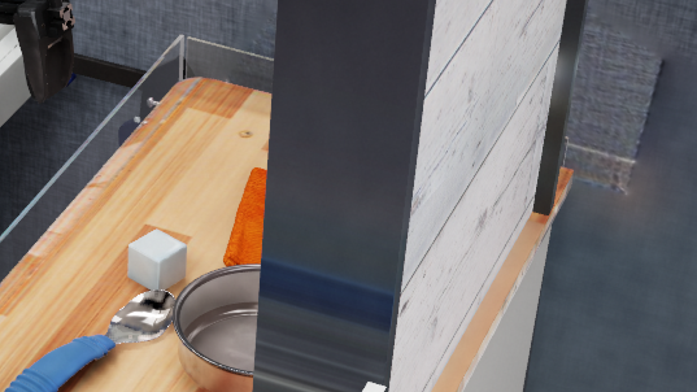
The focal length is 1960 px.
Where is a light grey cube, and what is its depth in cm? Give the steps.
Pixel: (151, 255)
Opposite edges: (128, 260), (186, 260)
Size in pixels = 186 - 128 = 58 px
True size: about 3.3 cm
Distance from the camera = focal length * true size / size in pixels = 1960 * 3.3 / 58 = 111.5 cm
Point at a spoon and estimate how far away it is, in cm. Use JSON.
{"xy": [139, 326], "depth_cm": 109.4}
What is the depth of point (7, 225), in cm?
150.2
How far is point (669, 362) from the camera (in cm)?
132.9
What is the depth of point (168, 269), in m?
1.114
